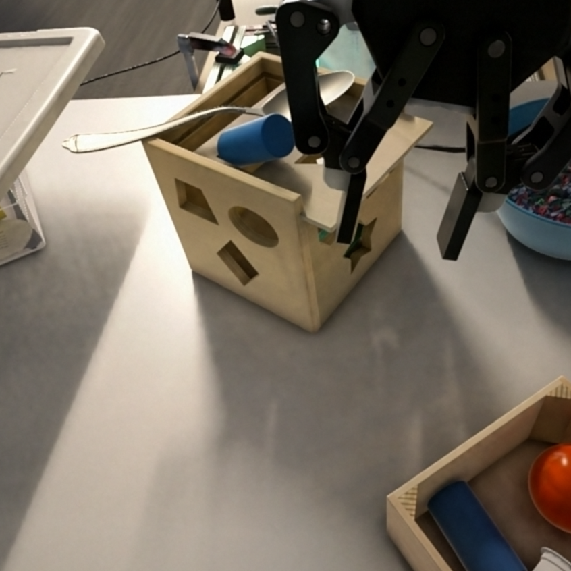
Say the depth of the blue bowl located at x=568, y=243. (Unit: centimetres) roughly 42.9 centimetres
depth of the metal utensil located at x=111, y=140
(Unit: centimetres) roughly 41.1 centimetres
If I'm looking through this camera, how far away is the block located at x=466, y=532? (Unit: centimetres) roughly 31.3 centimetres
nearer the camera? the point at x=69, y=185 or the point at x=425, y=395 the point at x=425, y=395
